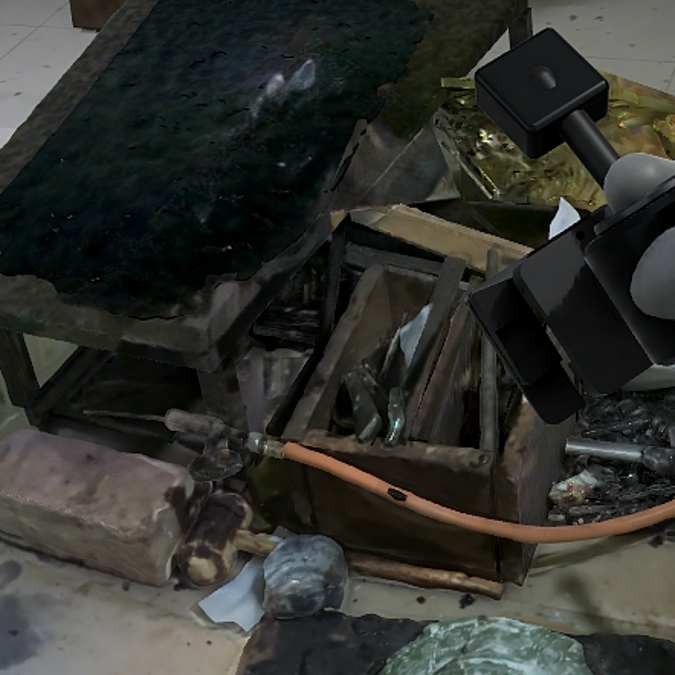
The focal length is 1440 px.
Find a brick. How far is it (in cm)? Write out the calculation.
Location: (130, 497)
Edge pixels: (62, 552), (103, 446)
Size in pixels = sqrt((103 - 62)^2 + (552 - 446)^2) = 114 px
Actual size: about 12.2 cm
Distance = focal length * actual size / size in pixels = 1440 * 12.2 / 114 = 154.1 cm
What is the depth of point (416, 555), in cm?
148.8
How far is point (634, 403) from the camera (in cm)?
165.0
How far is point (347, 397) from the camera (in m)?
1.538
